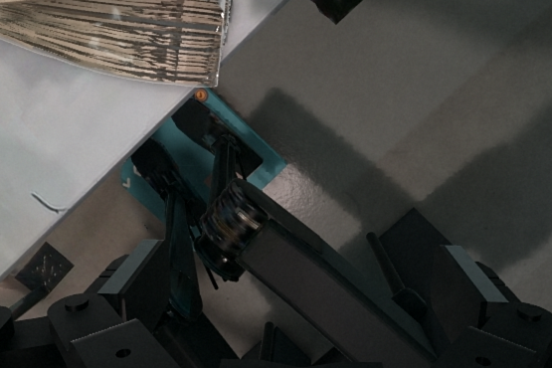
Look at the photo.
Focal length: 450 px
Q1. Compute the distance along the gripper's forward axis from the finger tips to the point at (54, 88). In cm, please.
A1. Approx. 27.3 centimetres.

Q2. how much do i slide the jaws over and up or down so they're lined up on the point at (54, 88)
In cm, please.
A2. Shift it 22.2 centimetres left and 4.0 centimetres up.

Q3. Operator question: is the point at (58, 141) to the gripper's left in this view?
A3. Yes

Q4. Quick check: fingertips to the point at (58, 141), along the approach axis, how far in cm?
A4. Something like 26.9 centimetres.

